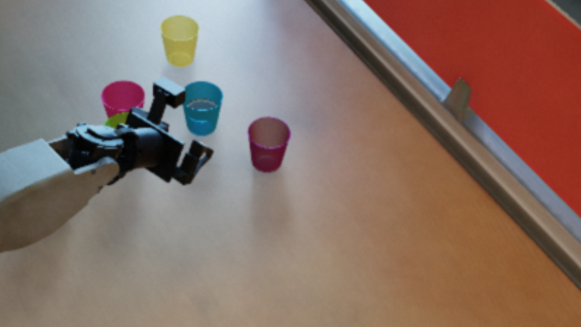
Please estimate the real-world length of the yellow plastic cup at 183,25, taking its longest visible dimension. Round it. About 10 centimeters.
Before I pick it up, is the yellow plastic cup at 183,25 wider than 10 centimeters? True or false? False.
